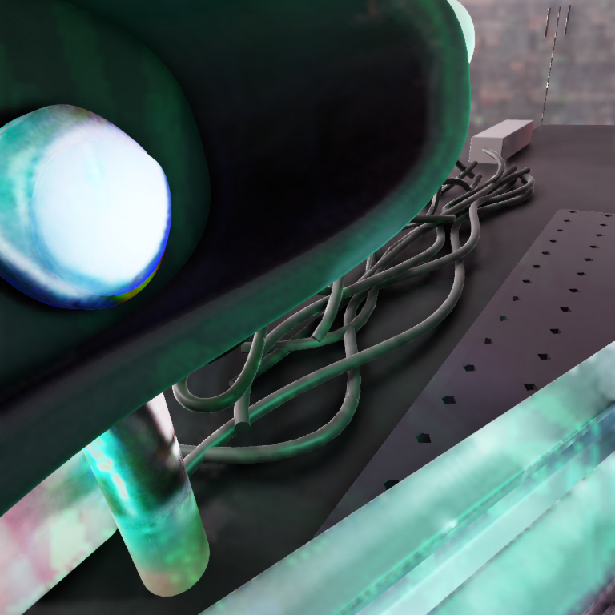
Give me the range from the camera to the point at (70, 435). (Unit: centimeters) About 8.3 cm
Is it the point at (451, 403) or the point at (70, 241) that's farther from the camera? The point at (451, 403)
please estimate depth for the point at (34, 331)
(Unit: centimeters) About 10.4 cm
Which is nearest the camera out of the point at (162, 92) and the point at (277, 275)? The point at (277, 275)
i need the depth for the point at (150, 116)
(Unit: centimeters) About 13.0 cm
